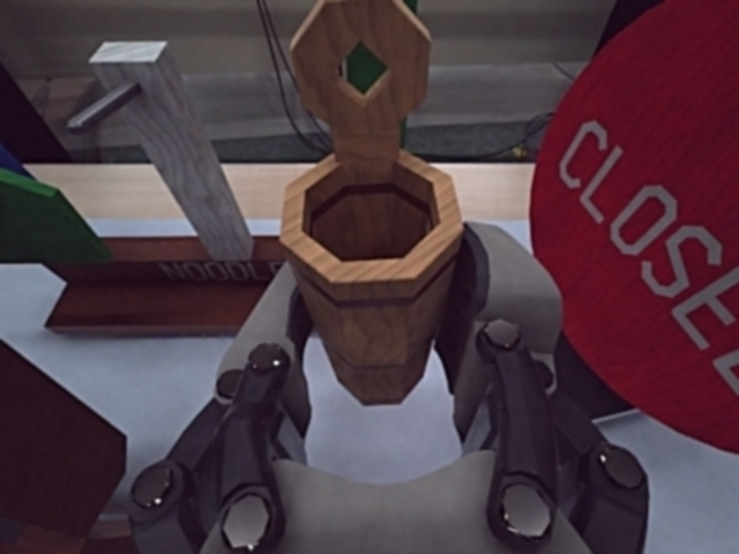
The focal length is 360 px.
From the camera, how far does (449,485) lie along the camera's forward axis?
0.06 m

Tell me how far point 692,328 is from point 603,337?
47 millimetres

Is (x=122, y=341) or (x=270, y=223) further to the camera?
(x=270, y=223)

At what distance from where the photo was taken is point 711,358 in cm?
13.7

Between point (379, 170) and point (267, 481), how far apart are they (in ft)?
0.25

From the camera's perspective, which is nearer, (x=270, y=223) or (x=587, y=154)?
(x=587, y=154)

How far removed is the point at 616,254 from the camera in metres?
0.17

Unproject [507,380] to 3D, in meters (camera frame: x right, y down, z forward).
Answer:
(0.027, 0.020, 0.070)

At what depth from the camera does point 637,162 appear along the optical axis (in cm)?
15.1

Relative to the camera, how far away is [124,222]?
328mm

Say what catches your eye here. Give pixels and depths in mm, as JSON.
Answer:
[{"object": "brown wooden container", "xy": [338, 225], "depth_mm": 110}]

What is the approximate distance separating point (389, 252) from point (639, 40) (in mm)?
130

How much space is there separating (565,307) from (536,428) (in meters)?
0.17

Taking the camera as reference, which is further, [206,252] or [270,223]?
[270,223]

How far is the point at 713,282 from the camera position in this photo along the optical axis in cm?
13.1

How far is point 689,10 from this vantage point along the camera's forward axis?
122 mm

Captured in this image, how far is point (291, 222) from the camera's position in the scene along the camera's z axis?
0.275 ft

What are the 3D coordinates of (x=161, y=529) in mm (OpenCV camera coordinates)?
(-38, 46, 66)
